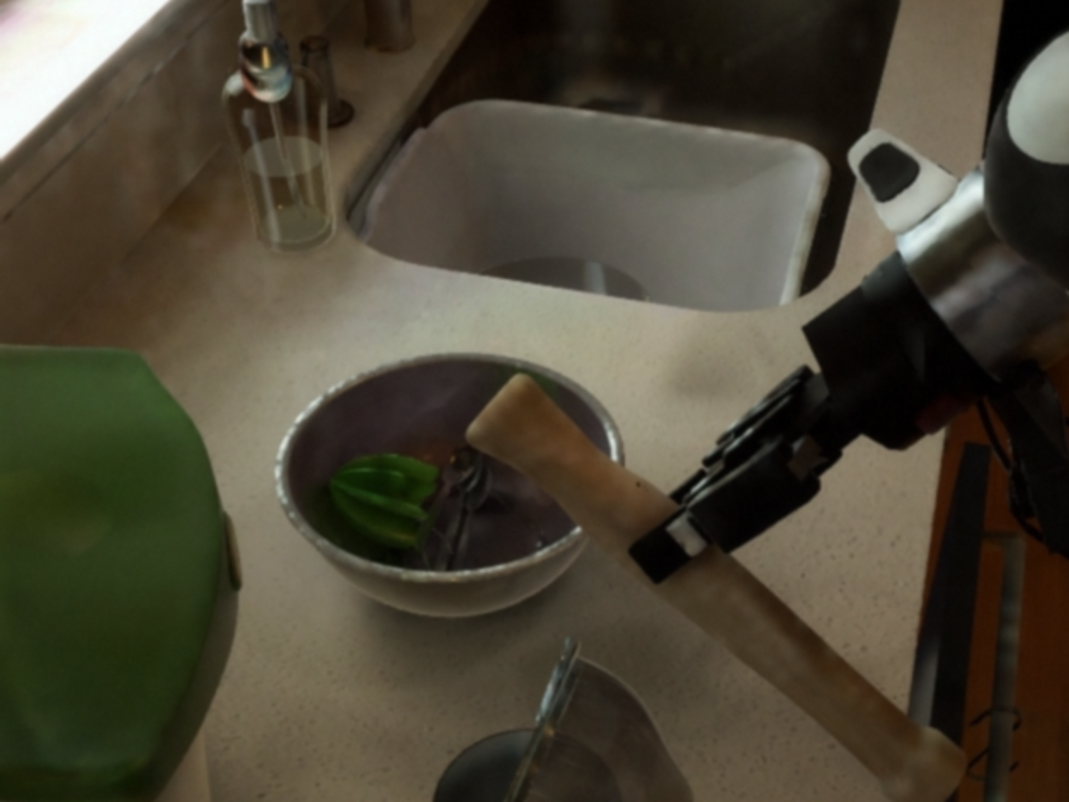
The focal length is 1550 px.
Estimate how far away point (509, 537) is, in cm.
95.5
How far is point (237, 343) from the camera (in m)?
1.096
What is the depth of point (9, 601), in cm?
60.6
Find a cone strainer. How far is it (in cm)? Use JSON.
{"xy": [586, 760], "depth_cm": 55.3}
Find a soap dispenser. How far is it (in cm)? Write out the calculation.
Position in the image: (295, 172)
Edge pixels: (224, 120), (326, 102)
Apparent size = sqrt((326 - 224)^2 + (120 - 102)^2) = 104 px
True size ≈ 7.4 cm
Distance = focal length * true size / apparent size = 1550 * 7.4 / 104 = 110.3 cm
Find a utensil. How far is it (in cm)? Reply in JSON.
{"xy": [463, 464], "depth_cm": 98.1}
